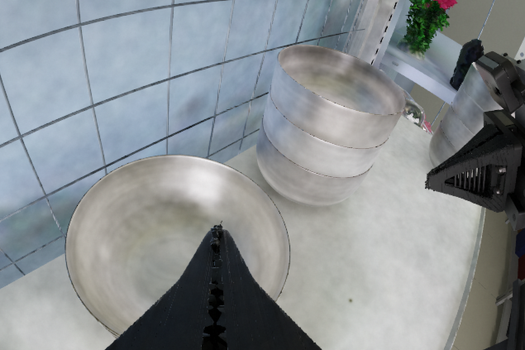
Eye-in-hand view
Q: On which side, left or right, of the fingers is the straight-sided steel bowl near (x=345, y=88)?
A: right
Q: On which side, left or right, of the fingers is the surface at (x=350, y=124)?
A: right
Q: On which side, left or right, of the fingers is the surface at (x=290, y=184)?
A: right
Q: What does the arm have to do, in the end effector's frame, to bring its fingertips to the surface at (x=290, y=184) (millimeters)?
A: 67 right, then 88 down, then 163 forward
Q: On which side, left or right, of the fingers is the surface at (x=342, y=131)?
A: right
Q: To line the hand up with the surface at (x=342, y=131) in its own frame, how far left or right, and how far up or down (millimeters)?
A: 98 right, then 19 down
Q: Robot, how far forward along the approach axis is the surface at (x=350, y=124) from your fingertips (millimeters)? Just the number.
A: 132
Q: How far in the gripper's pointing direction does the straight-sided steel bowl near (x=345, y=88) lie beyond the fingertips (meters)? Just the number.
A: 0.244
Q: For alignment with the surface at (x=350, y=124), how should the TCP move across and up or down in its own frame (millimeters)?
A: 102 right, then 11 down
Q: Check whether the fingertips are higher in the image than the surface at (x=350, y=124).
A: no
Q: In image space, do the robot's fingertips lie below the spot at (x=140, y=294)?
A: no
